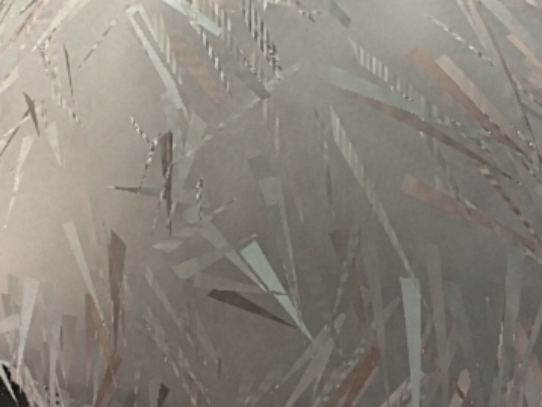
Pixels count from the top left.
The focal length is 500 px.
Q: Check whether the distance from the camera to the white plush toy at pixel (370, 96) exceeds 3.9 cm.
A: no
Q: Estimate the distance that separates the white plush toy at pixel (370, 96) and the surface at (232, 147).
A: 0.6 cm
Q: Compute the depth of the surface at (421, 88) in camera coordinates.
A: 1.9 cm
